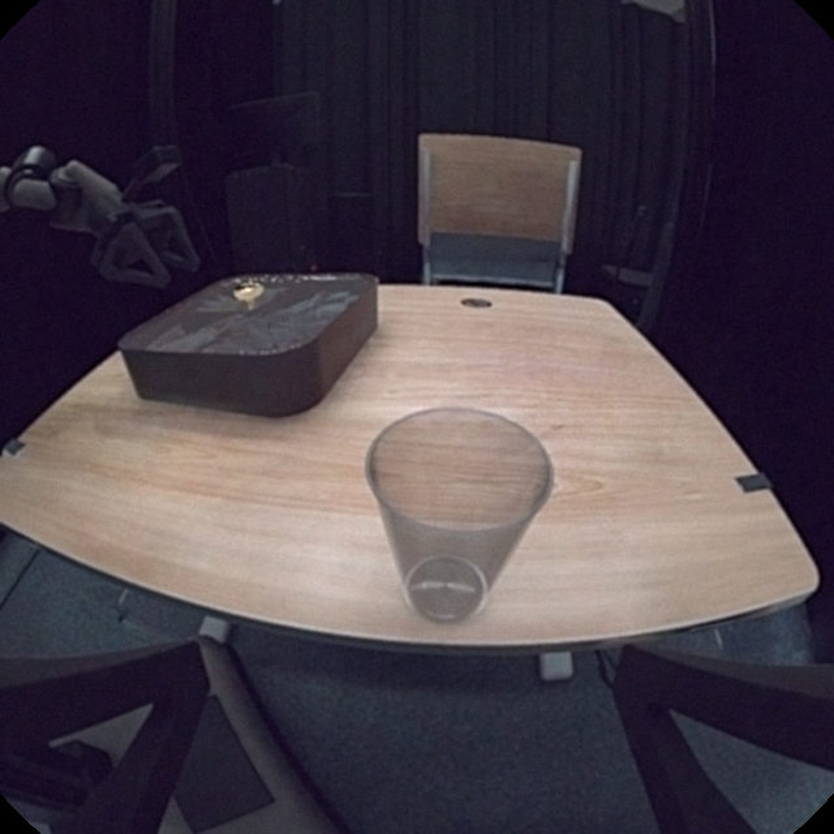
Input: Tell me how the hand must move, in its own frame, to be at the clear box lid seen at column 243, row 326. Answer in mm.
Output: 174 millimeters to the left, 133 millimeters up and 299 millimeters forward
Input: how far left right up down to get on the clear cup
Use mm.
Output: 28 millimeters to the right and 16 millimeters up
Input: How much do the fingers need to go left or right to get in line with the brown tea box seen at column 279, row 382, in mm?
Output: 112 millimeters to the left
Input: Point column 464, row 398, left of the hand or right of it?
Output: right
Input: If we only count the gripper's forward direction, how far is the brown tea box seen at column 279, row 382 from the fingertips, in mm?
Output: 244 millimeters
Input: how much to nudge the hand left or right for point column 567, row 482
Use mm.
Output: 110 millimeters to the right
